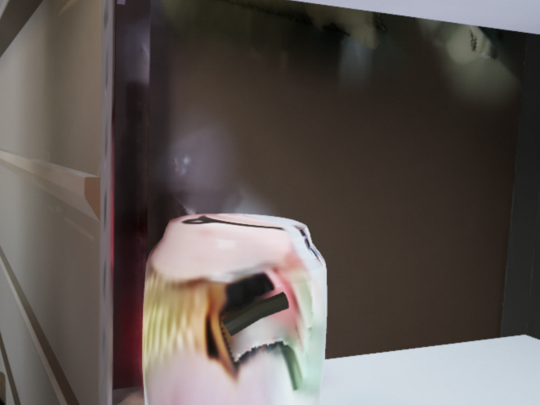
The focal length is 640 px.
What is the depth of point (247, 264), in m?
0.350
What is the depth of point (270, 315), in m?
0.351
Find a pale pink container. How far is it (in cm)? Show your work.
Pixel: (271, 317)
Edges: (142, 335), (325, 335)
Apparent size = 325 - 142 = 183 px
Actual size ~ 10.9 cm
Distance from the camera = focal length * actual size / apparent size = 640 * 10.9 / 183 = 38.1 cm
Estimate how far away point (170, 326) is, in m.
0.361
